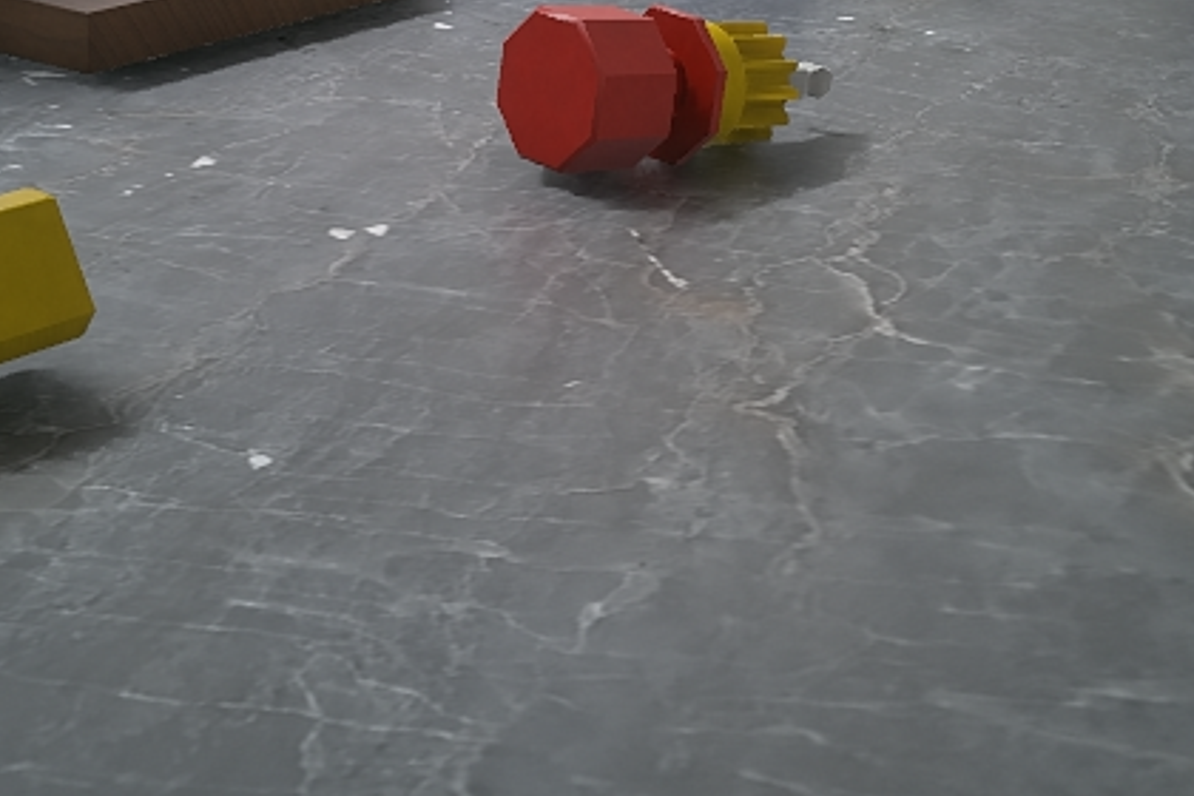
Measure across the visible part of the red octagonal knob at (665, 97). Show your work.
True span ≈ 3.3 cm
Edges: (665, 5), (665, 162)
Span in the image = 162 − 5 = 157 px
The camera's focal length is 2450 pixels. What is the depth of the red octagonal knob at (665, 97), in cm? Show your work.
Distance = focal length × true span / span in the image = 2450 × 3.3 / 157 = 51.5 cm
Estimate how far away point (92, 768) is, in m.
0.276
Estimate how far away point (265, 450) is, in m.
0.365
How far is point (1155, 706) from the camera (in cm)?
30.8
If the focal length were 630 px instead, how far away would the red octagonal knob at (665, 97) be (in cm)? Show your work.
Distance = focal length × true span / span in the image = 630 × 3.3 / 157 = 13.2 cm
